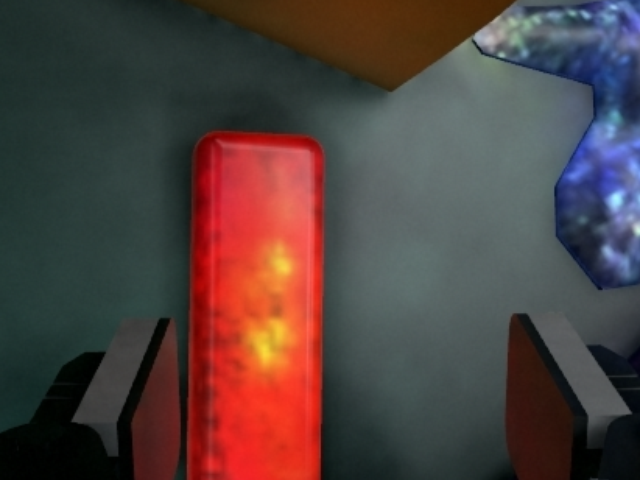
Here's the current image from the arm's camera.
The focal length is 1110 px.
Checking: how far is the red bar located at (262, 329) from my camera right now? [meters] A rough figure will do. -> approx. 0.21 meters
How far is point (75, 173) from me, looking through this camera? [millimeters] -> approx. 212 millimeters
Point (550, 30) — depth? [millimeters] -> approx. 224 millimeters
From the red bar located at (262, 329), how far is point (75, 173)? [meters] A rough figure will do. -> approx. 0.05 meters
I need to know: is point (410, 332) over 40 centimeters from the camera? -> no
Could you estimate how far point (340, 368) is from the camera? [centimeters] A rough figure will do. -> approx. 22 centimeters
